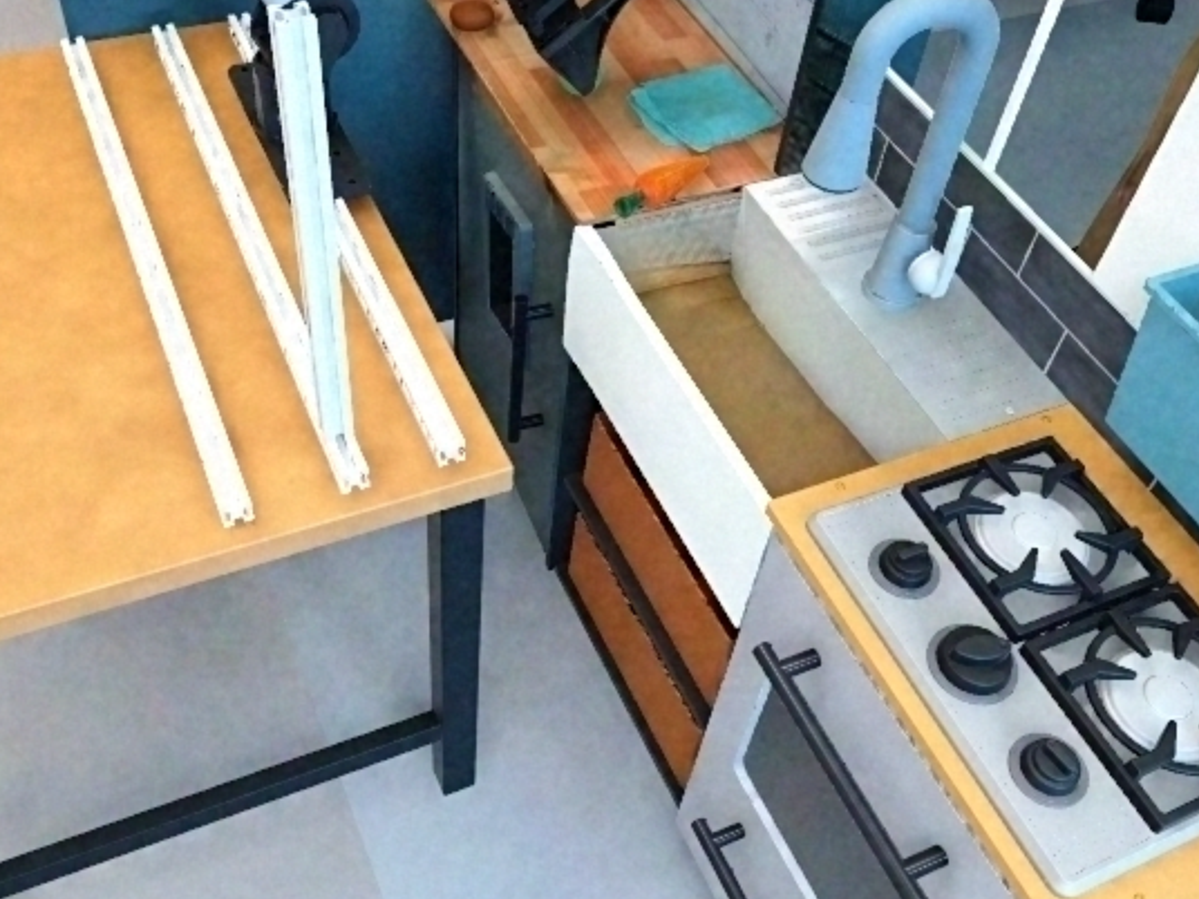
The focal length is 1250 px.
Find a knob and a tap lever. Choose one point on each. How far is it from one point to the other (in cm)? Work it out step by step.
Knob: at (980, 672), depth: about 78.2 cm
Tap lever: at (929, 273), depth: about 97.1 cm
Gap across the image: about 28.0 cm
Depth gap = 97.1 - 78.2 = 18.9 cm
Total distance = sqrt(gap across the image^2 + depth gap^2) = sqrt(28.0^2 + 18.9^2) = 33.8 cm
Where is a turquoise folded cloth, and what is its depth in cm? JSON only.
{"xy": [705, 115], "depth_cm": 116.1}
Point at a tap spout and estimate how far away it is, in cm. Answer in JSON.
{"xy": [907, 16], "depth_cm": 81.8}
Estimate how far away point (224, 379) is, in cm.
91.4
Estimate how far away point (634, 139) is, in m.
1.14
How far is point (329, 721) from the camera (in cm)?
132.3
